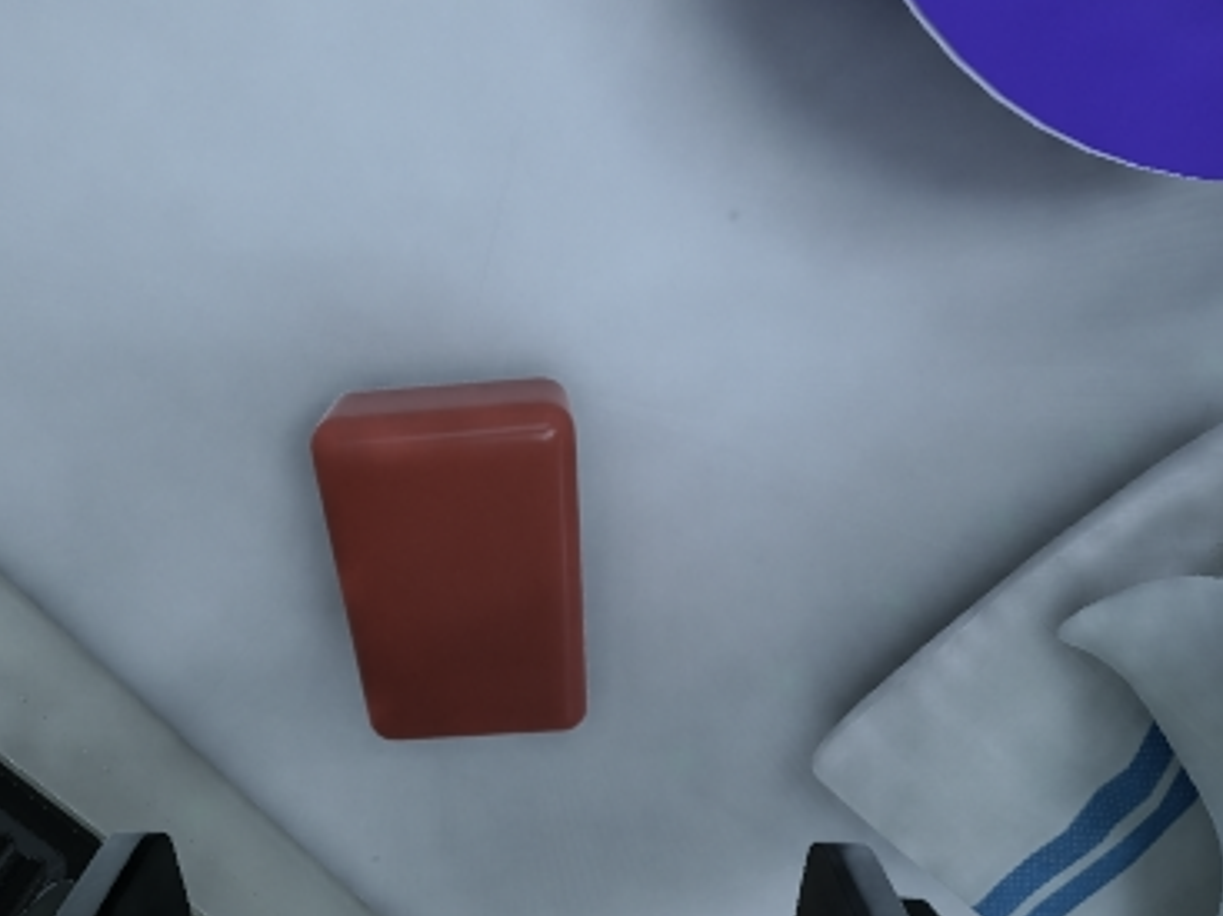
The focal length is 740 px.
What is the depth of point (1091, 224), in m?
0.18
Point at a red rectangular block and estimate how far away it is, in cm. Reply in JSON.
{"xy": [444, 524], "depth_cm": 18.0}
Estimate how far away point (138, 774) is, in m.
0.24
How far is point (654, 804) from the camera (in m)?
0.27
